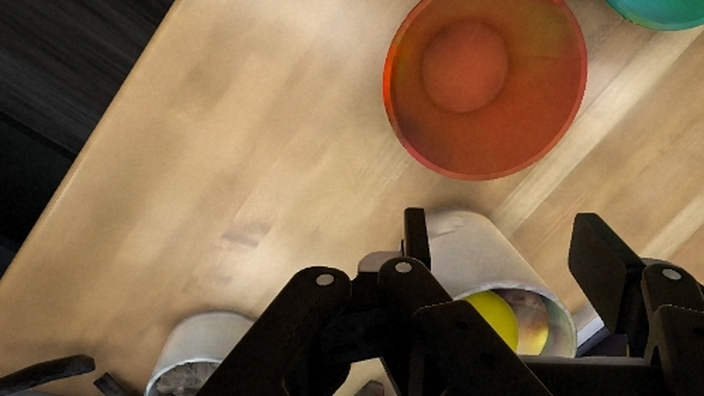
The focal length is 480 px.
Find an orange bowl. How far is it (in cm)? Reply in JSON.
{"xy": [442, 75], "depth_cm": 32.9}
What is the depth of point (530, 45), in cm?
30.7
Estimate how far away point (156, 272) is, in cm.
36.1
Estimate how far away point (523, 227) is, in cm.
38.6
